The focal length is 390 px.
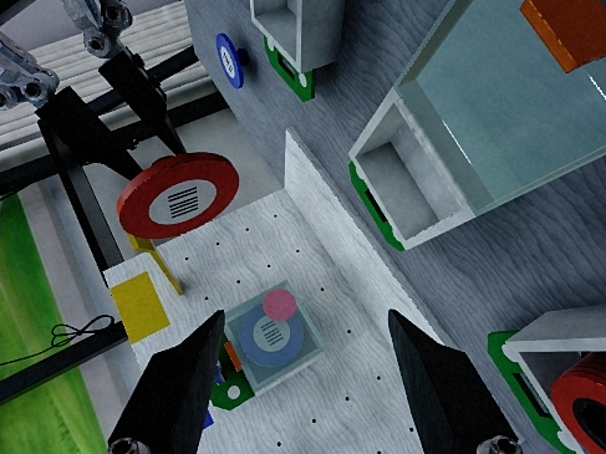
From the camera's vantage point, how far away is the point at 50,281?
105.7cm

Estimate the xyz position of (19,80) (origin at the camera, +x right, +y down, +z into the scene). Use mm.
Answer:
(-109, -56, 149)

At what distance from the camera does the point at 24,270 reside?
1.06 metres

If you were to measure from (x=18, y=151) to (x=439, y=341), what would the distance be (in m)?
1.21

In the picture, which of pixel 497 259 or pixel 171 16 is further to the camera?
pixel 171 16

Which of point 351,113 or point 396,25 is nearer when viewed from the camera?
point 396,25

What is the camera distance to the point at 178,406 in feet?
0.28

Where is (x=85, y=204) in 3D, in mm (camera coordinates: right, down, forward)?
(-493, -51, 878)

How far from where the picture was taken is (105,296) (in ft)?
3.45

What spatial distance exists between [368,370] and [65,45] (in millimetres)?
1381

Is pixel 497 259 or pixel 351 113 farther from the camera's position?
pixel 351 113

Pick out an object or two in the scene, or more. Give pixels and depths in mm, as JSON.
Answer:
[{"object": "pack", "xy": [263, 331], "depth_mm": 359}, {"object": "red cap", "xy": [171, 194], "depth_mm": 178}, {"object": "blue cap", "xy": [232, 57], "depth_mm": 422}, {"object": "clamshell box", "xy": [312, 30], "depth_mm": 255}]

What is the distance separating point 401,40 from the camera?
224mm

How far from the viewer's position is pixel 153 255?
34.1 cm

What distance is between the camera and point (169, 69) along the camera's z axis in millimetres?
999

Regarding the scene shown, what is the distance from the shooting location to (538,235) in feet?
0.66

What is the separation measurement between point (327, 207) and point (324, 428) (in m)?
0.22

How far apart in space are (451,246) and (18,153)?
1.21 m
